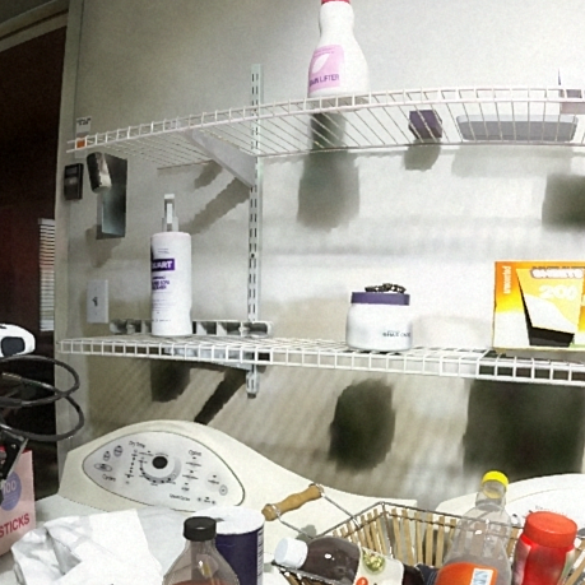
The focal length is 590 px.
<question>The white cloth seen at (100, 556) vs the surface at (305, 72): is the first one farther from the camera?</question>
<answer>No</answer>
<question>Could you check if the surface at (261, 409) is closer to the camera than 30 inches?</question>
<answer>No</answer>
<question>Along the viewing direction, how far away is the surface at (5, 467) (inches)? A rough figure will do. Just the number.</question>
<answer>23</answer>
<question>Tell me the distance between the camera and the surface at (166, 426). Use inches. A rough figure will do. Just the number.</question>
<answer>40</answer>
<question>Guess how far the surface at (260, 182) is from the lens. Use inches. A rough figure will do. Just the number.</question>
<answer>49</answer>
